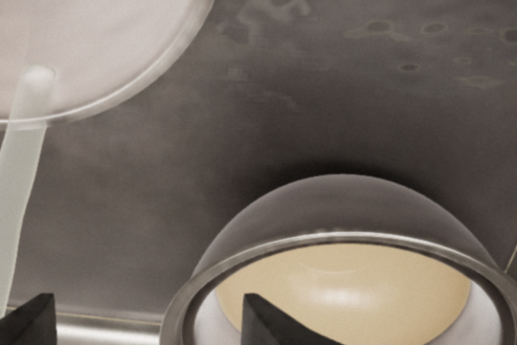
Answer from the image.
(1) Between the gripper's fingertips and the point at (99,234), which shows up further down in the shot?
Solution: the gripper's fingertips
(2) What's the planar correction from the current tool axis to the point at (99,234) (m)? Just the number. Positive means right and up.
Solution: [-0.030, -0.124]
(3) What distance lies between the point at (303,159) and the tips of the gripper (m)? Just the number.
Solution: 0.259
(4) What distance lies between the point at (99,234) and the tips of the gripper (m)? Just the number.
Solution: 0.297
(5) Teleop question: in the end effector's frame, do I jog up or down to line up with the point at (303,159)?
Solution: down
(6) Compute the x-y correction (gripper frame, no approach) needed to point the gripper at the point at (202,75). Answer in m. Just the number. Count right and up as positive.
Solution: [0.023, -0.021]
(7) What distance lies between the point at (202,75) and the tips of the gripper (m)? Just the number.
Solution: 0.235
